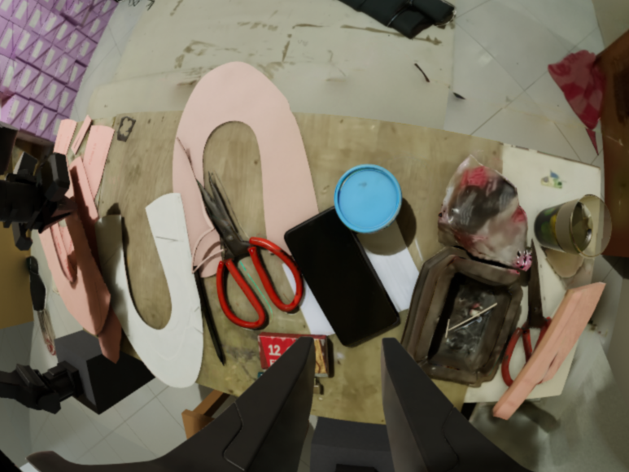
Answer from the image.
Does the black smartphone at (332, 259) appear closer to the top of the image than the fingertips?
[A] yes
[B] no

[A] yes

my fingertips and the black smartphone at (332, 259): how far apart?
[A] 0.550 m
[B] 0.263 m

[B] 0.263 m

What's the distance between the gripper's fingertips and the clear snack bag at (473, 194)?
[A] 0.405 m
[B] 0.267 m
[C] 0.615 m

[B] 0.267 m

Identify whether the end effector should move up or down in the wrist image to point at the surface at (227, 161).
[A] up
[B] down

[A] up

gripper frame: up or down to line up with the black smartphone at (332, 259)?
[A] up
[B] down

[B] down

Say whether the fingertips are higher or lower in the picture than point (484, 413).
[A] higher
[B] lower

[A] higher

